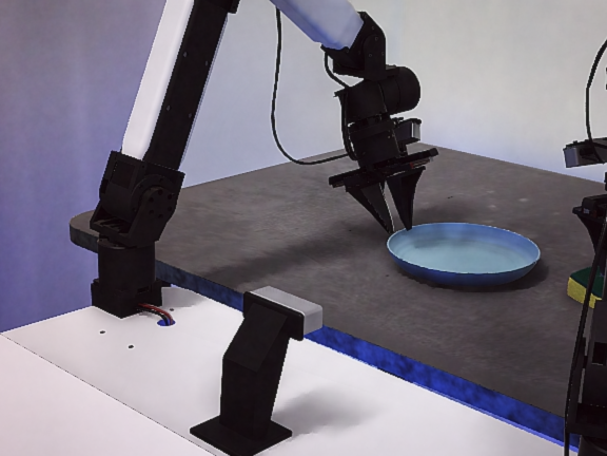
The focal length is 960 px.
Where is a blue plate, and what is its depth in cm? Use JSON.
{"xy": [503, 248], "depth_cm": 130.3}
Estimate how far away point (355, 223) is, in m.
1.402
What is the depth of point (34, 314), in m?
2.155
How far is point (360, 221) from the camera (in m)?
1.412
